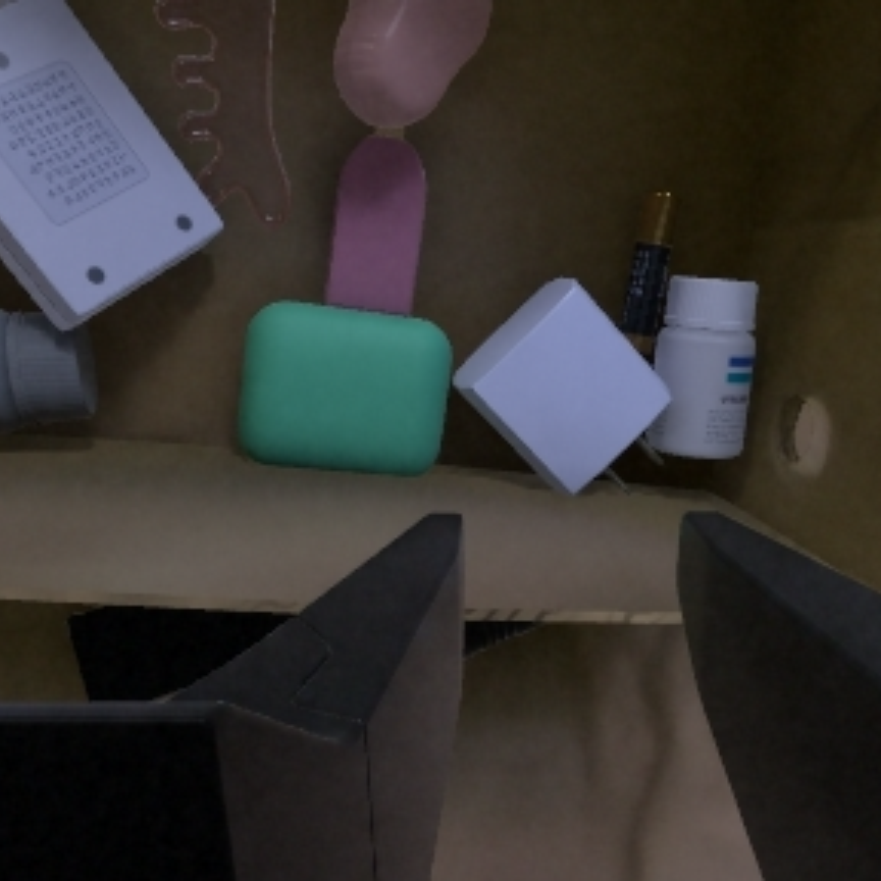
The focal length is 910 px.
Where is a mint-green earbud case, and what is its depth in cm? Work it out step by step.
Location: (313, 371)
Edge pixels: (242, 380), (445, 400)
Span in the image = √((445 − 242)² + (400 − 380)²) = 204 px
Real span ≈ 5.2 cm
Depth = focal length × real span ÷ span in the image = 910 × 5.2 ÷ 204 = 23.2 cm
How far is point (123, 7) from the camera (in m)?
0.22
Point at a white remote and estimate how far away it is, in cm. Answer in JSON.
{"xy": [84, 157], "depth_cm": 20.7}
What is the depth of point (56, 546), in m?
0.17
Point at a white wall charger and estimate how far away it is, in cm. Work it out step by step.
Location: (594, 386)
Edge pixels: (504, 324), (626, 446)
Span in the image = √((626 − 504)² + (446 − 324)²) = 173 px
Real span ≈ 4.7 cm
Depth = focal length × real span ÷ span in the image = 910 × 4.7 ÷ 173 = 24.7 cm
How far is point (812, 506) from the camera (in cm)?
22.4
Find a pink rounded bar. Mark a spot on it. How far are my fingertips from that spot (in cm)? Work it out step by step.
Where the fingertips would meet: pixel (570, 554), depth ≈ 11.1 cm
Pink rounded bar: pixel (380, 286), depth ≈ 23.9 cm
Ahead = object depth − fingertip depth = 23.9 − 11.1 = 12.8 cm
Right of the fingertips ≈ -3.7 cm
Down from the fingertips ≈ -5.4 cm
Distance = √(ahead² + right² + down²) = √(12.8² + (-3.7)² + (-5.4)²) = 14.4 cm
